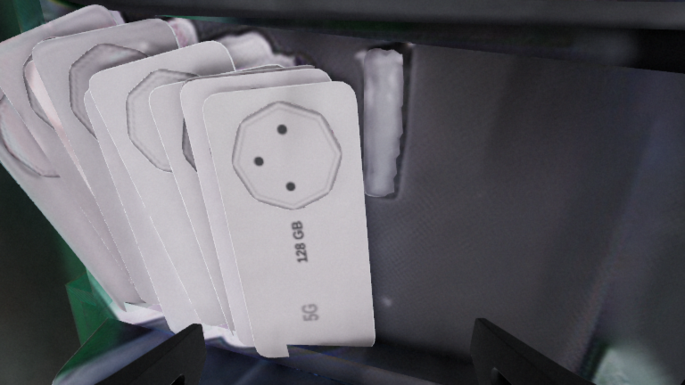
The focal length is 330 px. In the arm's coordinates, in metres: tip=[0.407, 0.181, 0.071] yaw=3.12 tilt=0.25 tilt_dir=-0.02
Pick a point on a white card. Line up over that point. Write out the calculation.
White card: at (289, 132)
Going straight down, the gripper lands at: (375, 229)
Gap right in the image ~ -0.044 m
Gap up in the image ~ 0.053 m
Image right, in the arm's axes = (cos(yaw), sin(yaw)) = (cos(3.12), sin(3.12)) = (-1.000, 0.022)
Image up, in the arm's axes = (-sin(yaw), cos(yaw)) = (-0.022, -1.000)
Move = gap right * image right + gap up * image up = -0.044 * (-1.000, 0.022) + 0.053 * (-0.022, -1.000) = (0.043, -0.054) m
Goal = tip + move = (0.407, 0.181) + (0.043, -0.054) = (0.450, 0.127) m
Length of the move = sqrt(0.043**2 + (-0.054)**2) = 0.069 m
Lined up before the move (within 0.02 m)? 0.069 >= 0.02, so no
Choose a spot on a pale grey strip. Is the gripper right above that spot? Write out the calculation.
Pale grey strip: at (388, 114)
Going straight down, the gripper lands at: (375, 229)
Gap right in the image ~ 0.003 m
Gap up in the image ~ 0.063 m
Image right, in the arm's axes = (cos(yaw), sin(yaw)) = (cos(3.12), sin(3.12)) = (-1.000, 0.022)
Image up, in the arm's axes = (-sin(yaw), cos(yaw)) = (-0.022, -1.000)
Move = gap right * image right + gap up * image up = 0.003 * (-1.000, 0.022) + 0.063 * (-0.022, -1.000) = (-0.004, -0.063) m
Goal = tip + move = (0.407, 0.181) + (-0.004, -0.063) = (0.403, 0.118) m
Length of the move = sqrt((-0.004)**2 + (-0.063)**2) = 0.063 m
Lined up (within 0.02 m)? 0.063 >= 0.02, so no
